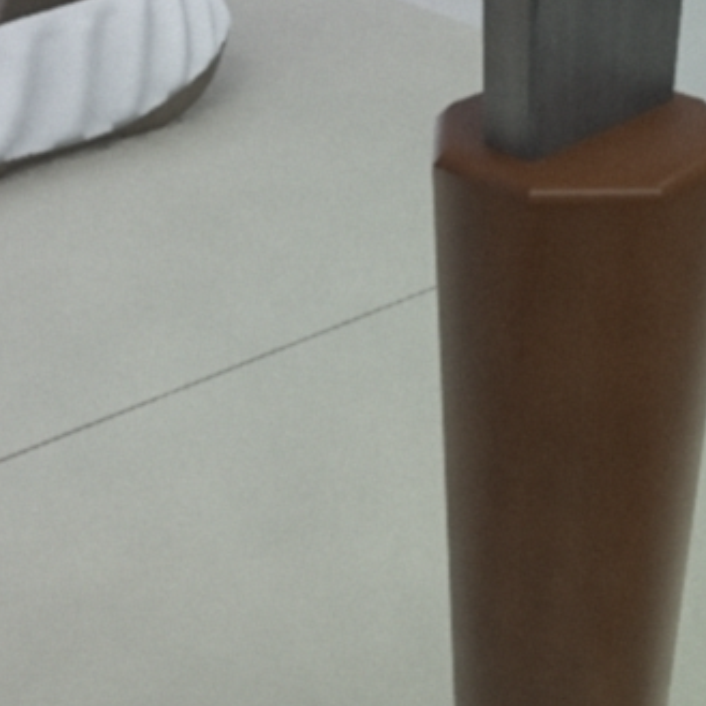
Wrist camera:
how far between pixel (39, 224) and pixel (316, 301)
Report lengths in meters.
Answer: About 0.104 m.
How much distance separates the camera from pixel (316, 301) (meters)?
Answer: 0.293 m or so.
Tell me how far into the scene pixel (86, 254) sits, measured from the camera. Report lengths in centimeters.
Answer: 32.5 cm, roughly.
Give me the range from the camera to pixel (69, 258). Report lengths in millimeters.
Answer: The camera is 324 mm from pixel (69, 258).
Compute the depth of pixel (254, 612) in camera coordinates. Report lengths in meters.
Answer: Its depth is about 0.201 m.
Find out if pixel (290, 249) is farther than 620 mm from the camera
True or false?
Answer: False.
